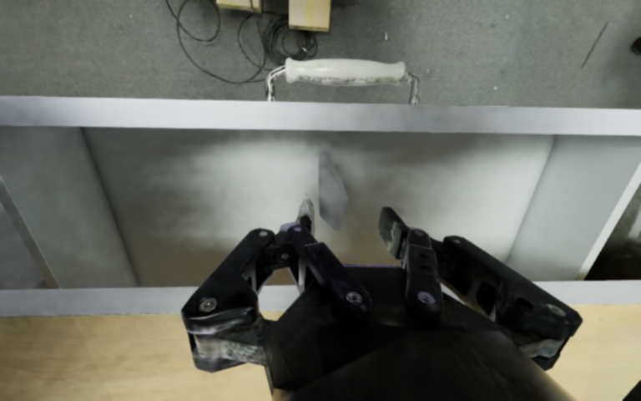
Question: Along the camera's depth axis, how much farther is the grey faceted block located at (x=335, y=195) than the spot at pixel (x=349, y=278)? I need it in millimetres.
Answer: by 108 millimeters

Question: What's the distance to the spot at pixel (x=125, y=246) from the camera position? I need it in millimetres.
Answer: Maybe 294 millimeters.

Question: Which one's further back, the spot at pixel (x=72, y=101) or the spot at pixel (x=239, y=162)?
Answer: The spot at pixel (x=239, y=162) lies farther out.

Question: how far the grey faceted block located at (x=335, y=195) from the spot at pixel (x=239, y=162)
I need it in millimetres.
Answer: About 135 millimeters.

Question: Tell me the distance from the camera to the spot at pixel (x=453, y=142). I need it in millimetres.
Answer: Somewhere near 261 millimeters.

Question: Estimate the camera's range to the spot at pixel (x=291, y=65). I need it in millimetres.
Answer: That's 177 millimeters.

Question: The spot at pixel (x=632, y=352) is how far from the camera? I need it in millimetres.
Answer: Estimated at 208 millimeters.

